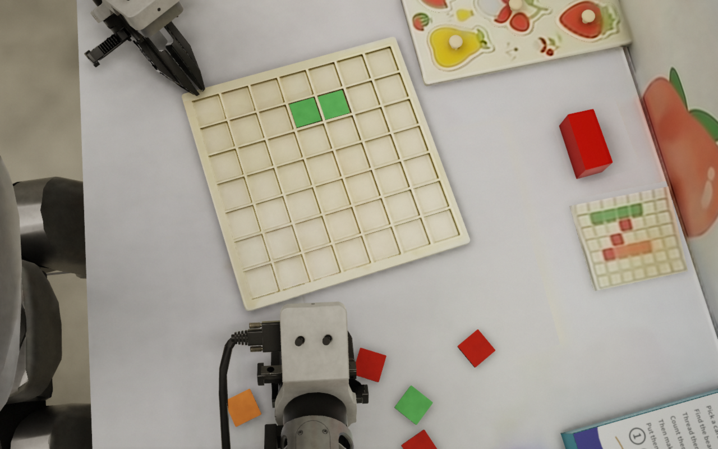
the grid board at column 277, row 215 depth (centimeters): 74.8
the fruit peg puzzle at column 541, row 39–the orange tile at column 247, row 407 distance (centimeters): 45.3
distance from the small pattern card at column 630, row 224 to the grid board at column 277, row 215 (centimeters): 33.3
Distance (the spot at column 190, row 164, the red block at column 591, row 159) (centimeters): 37.4
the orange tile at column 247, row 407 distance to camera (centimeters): 70.5
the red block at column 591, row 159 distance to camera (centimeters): 74.9
